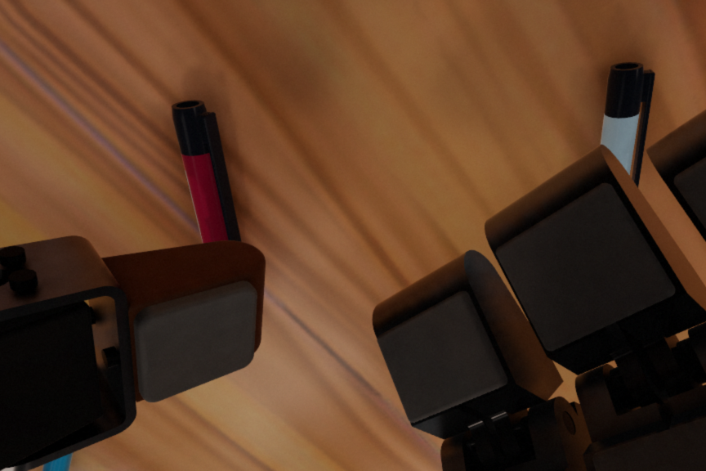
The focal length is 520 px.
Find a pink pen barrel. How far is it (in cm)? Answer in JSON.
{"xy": [188, 129], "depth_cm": 14.2}
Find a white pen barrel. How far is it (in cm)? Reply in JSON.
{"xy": [621, 109], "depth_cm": 14.5}
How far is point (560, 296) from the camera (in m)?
0.099
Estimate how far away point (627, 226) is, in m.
0.092
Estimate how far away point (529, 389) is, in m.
0.107
